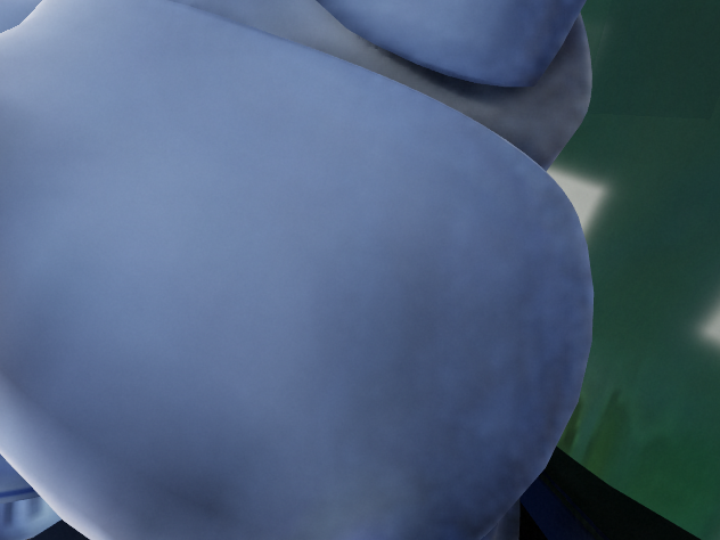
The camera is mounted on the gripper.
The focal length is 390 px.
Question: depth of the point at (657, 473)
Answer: 26.3 centimetres

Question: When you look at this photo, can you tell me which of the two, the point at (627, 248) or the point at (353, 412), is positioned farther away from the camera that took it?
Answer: the point at (627, 248)

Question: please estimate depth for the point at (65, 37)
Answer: 3.5 centimetres

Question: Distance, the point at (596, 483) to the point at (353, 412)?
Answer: 5.4 centimetres

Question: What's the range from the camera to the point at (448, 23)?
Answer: 3.3 centimetres

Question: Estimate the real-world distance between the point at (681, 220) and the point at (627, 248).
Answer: 3.3 centimetres

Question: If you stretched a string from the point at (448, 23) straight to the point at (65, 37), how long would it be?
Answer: 3.3 centimetres

